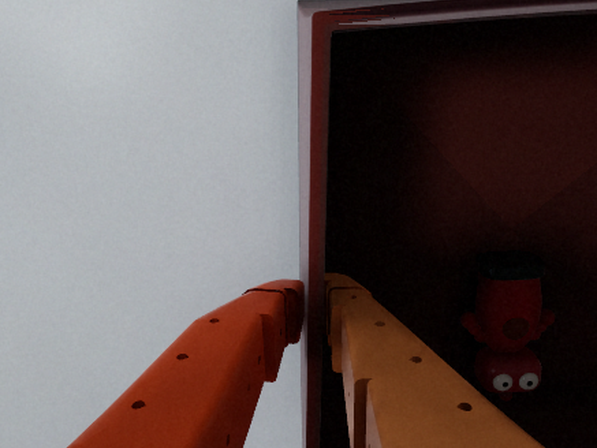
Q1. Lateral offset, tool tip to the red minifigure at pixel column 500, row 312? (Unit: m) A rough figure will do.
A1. 0.06 m right

